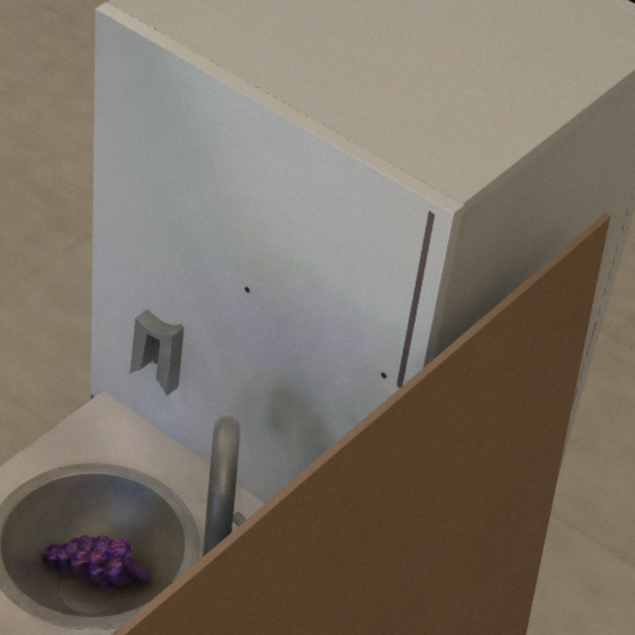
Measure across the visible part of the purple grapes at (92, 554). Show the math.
Real span ≈ 7.4 cm
Edge pixels: (62, 542), (149, 577)
Span in pixels = √((149 - 62)² + (577 - 542)²) = 94 px
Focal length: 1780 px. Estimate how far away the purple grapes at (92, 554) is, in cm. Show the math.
Depth = focal length × real span / span in pixels = 1780 × 7.4 / 94 = 140.1 cm
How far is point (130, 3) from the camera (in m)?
1.244
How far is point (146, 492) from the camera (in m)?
1.416
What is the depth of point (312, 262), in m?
1.220
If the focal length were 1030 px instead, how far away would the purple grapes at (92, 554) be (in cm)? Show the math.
Depth = focal length × real span / span in pixels = 1030 × 7.4 / 94 = 81.1 cm
